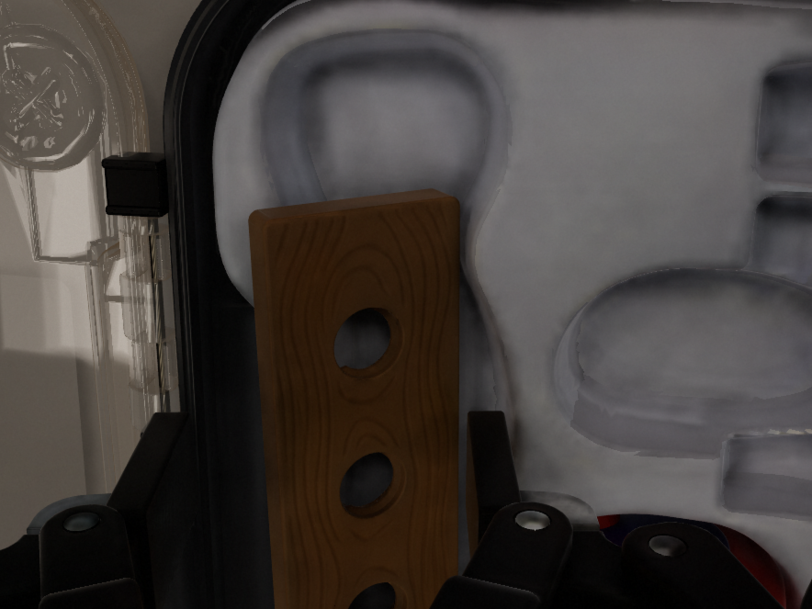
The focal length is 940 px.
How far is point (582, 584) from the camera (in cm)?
13.3
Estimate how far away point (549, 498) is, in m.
0.155
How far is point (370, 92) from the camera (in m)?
0.185
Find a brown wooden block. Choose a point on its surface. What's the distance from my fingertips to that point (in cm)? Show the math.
Where the fingertips would meet: at (332, 447), depth ≈ 18.8 cm
Brown wooden block: at (327, 569), depth ≈ 19.0 cm
Ahead = object depth - fingertip depth = 19.0 - 18.8 = 0.2 cm
Right of the fingertips ≈ -0.1 cm
Down from the fingertips ≈ 2.5 cm
Distance = sqrt(ahead^2 + right^2 + down^2) = sqrt(0.2^2 + (-0.1)^2 + 2.5^2) = 2.5 cm
